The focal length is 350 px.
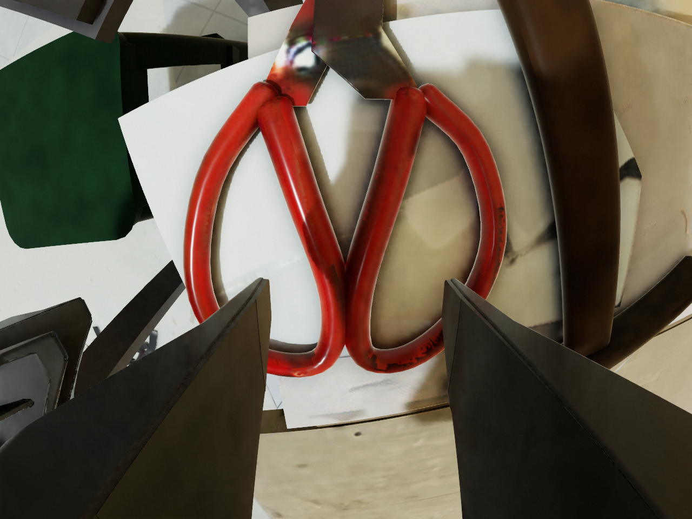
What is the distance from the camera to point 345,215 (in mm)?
114

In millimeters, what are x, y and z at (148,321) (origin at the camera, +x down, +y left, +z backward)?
(104, 331, -511)

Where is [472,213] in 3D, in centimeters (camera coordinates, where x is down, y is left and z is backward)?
(-1.6, -4.4, -11.5)

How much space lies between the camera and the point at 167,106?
3.83 inches

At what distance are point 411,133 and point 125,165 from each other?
325 millimetres

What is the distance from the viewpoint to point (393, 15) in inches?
3.74

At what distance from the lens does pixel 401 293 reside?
0.414ft

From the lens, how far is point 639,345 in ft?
0.409

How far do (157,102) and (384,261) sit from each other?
0.097 metres

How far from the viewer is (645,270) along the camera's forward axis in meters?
0.135

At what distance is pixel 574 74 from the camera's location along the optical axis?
0.083 m

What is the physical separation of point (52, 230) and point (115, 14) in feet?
1.179

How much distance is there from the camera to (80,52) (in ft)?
0.804

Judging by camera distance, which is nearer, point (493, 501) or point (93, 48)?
point (493, 501)

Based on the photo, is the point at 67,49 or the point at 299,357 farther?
the point at 67,49

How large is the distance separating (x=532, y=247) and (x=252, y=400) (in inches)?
4.40

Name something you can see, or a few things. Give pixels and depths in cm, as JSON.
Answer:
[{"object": "red handled scissors", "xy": [359, 41], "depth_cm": 8.7}]

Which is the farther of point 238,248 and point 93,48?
point 93,48
